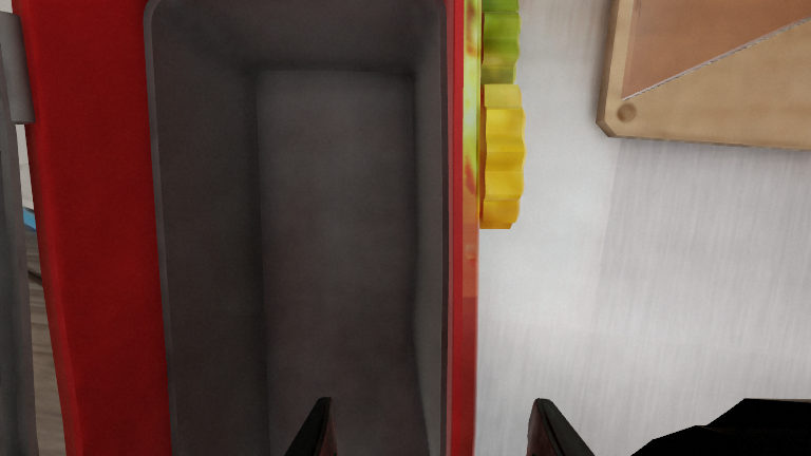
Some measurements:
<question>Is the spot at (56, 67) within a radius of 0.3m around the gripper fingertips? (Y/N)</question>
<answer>Y.</answer>
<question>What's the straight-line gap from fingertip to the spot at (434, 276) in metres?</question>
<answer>0.062</answer>
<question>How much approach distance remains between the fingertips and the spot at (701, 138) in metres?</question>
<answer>0.111</answer>
